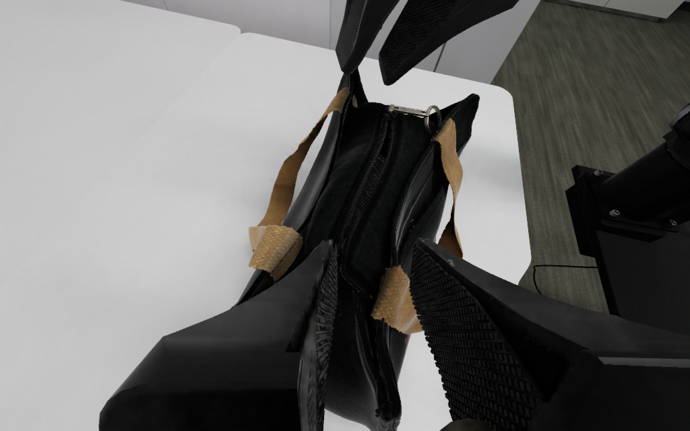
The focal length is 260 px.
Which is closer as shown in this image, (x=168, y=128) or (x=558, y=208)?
(x=168, y=128)

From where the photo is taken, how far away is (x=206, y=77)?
0.482 metres

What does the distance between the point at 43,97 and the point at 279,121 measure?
393mm

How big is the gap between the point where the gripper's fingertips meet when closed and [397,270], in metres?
0.029

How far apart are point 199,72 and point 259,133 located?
206 mm

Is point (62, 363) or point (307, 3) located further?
point (307, 3)

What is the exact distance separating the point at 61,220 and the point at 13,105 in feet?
0.893

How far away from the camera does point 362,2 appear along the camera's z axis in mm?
121

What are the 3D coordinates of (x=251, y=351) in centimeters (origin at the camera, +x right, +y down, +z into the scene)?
(-1.1, 1.7, 3.1)

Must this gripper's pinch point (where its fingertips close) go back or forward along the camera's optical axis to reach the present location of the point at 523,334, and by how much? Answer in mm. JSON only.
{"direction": "back", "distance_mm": 61}

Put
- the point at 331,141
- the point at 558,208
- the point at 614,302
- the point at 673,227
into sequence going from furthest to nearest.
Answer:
the point at 558,208 → the point at 673,227 → the point at 614,302 → the point at 331,141

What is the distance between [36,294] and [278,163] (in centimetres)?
31.1

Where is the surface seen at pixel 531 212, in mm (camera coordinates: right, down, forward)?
(952, -15, 1299)

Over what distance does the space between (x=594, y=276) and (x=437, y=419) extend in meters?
1.372

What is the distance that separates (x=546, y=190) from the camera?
1.375 m

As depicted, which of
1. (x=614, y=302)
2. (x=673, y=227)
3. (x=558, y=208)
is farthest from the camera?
(x=558, y=208)

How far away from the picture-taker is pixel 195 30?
55.8 cm

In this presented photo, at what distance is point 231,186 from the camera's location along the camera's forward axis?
0.367 m

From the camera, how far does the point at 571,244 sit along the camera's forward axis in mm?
1222

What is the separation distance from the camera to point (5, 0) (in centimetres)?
56.3

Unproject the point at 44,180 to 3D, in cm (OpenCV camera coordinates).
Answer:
(-41.3, -4.9, 35.1)

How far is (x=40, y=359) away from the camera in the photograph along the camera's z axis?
25.2 cm

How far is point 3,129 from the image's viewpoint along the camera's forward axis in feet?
1.273

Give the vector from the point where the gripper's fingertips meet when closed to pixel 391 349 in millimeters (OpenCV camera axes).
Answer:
(20, 72, 68)

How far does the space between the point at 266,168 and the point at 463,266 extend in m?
0.362

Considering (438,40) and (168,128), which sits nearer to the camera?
(438,40)

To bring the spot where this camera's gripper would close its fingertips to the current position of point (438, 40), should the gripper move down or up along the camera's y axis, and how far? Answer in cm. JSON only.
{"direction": "up", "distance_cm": 10.7}
